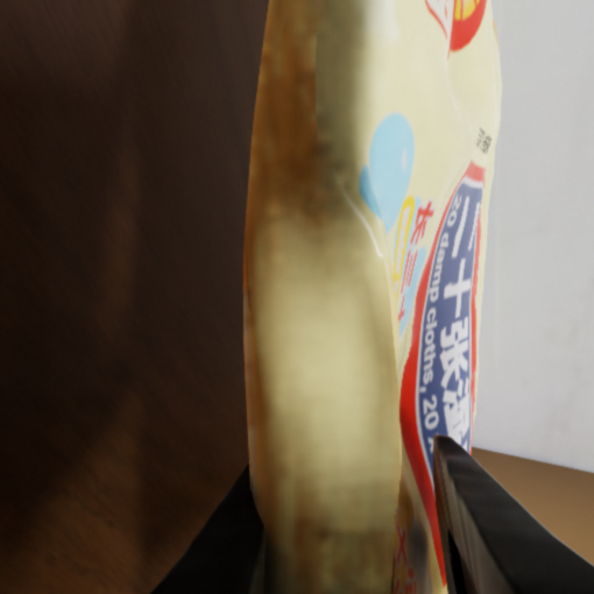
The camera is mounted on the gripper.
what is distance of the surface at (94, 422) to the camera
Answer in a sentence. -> The distance from the camera to the surface at (94, 422) is 5.6 inches.
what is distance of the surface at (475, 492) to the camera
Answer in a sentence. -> The distance from the camera to the surface at (475, 492) is 2.7 inches.
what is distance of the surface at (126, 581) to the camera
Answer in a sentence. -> The distance from the camera to the surface at (126, 581) is 6.5 inches.
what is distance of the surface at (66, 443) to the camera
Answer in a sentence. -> The distance from the camera to the surface at (66, 443) is 5.4 inches.
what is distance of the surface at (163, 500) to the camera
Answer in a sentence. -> The distance from the camera to the surface at (163, 500) is 6.9 inches.
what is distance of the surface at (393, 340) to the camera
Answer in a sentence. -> The distance from the camera to the surface at (393, 340) is 2.2 inches.
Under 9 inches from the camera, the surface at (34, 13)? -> yep
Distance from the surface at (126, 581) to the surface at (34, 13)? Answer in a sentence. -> The estimated distance from the surface at (126, 581) to the surface at (34, 13) is 5.8 inches.
